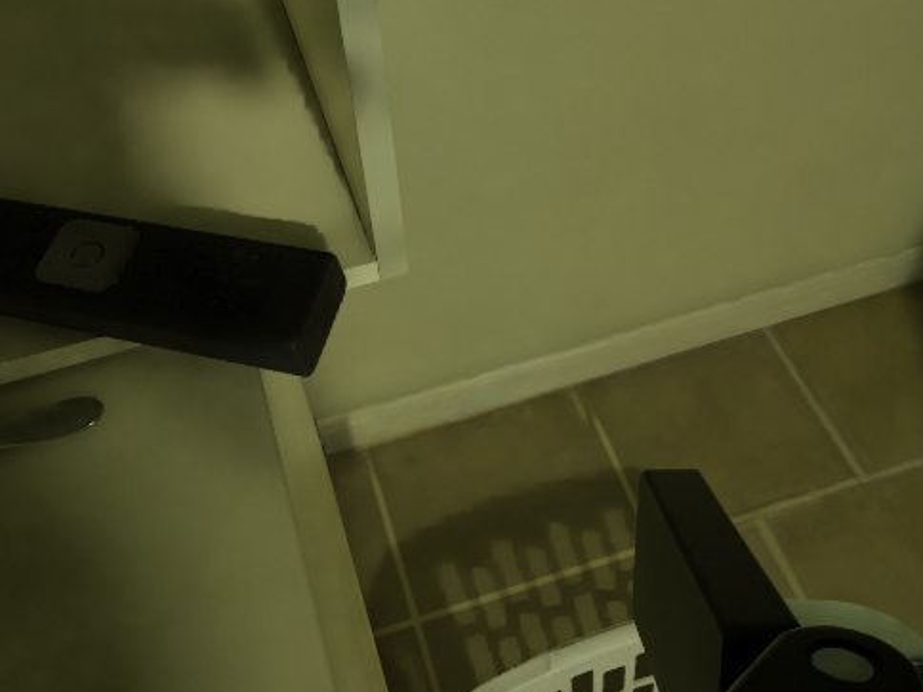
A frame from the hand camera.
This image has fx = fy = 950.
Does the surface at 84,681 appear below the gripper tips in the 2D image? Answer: Yes.
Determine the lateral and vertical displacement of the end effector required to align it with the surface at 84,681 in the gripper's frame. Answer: Left 0.104 meters; down 0.142 meters.
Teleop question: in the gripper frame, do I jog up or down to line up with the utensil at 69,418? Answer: Down.
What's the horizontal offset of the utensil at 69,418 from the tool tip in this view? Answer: Left 0.132 meters.
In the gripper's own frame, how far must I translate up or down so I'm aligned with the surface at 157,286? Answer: Down 0.023 meters.
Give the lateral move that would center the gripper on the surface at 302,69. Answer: Left 0.053 meters.
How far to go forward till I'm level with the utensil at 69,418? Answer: About 0.237 meters.
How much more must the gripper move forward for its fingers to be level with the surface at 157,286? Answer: About 0.243 meters.
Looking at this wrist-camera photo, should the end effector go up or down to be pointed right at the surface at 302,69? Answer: Up.
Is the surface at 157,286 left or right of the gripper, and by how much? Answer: Left 0.094 meters.
